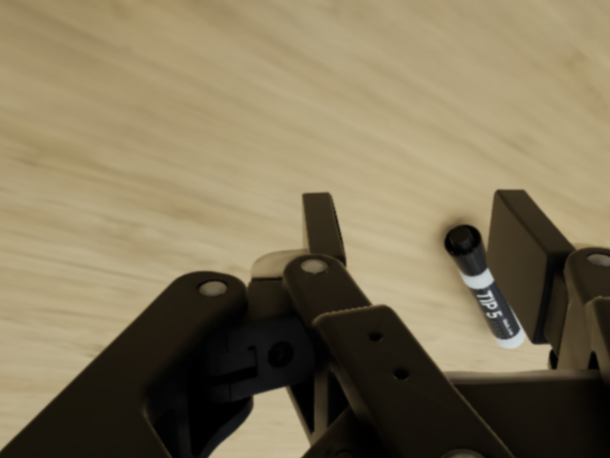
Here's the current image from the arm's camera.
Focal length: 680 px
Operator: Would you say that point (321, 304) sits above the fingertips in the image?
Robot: Nope.
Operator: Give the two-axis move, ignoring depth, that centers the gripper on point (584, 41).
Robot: 9.3cm to the right, 2.3cm up.
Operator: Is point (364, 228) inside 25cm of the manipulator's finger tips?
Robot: Yep.
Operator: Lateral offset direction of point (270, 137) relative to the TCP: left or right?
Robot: Left.
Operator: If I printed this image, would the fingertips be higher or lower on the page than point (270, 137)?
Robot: Lower.
